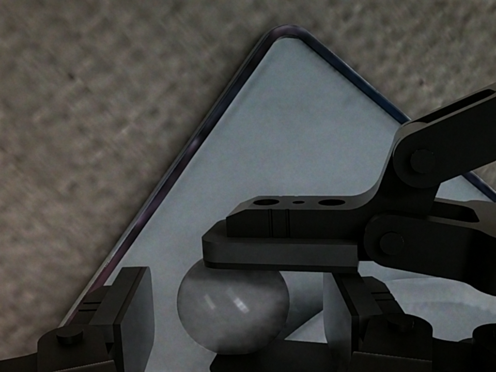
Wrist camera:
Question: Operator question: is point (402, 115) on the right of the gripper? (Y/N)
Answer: Y

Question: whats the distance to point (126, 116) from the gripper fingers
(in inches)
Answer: about 3.7 in

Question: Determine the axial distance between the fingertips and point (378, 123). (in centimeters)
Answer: about 9.8 cm

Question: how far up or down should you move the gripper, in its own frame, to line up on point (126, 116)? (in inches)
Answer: up 1.6 in

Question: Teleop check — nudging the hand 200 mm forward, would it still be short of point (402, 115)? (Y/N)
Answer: N

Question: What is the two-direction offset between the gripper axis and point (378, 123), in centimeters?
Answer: right 5.7 cm; up 3.6 cm

